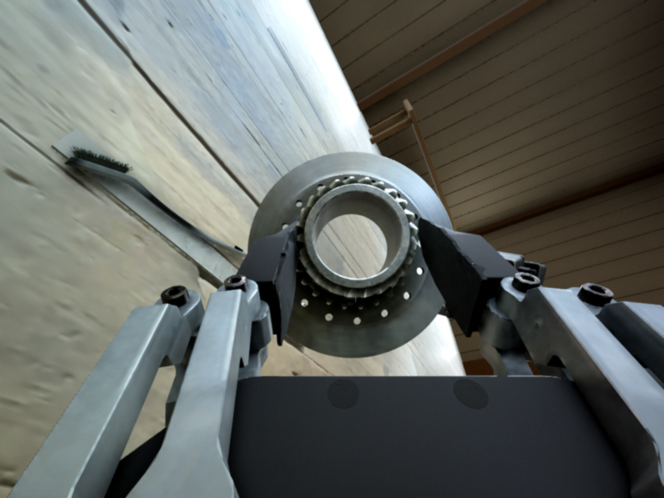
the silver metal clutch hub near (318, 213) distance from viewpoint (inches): 4
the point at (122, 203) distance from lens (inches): 11
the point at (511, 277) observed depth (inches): 3
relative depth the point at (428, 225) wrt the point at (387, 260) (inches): -1
